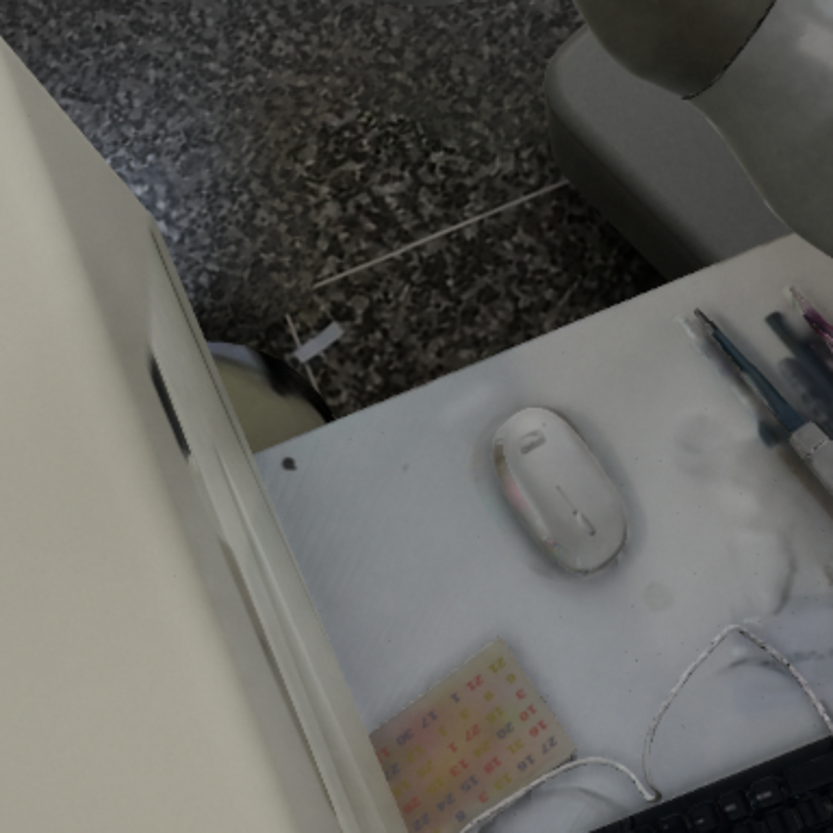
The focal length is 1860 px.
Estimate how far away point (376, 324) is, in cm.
209.3
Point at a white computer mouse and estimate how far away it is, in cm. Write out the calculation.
Position in the image: (593, 521)
Edge pixels: (510, 418), (607, 563)
Span in the image = sqrt((607 - 510)^2 + (563 - 418)^2) = 174 px
Physical span ≈ 10.4 cm
Distance = focal length * physical span / span in the image = 1860 * 10.4 / 174 = 111.2 cm
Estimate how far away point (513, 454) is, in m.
1.108
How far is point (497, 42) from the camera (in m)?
2.134
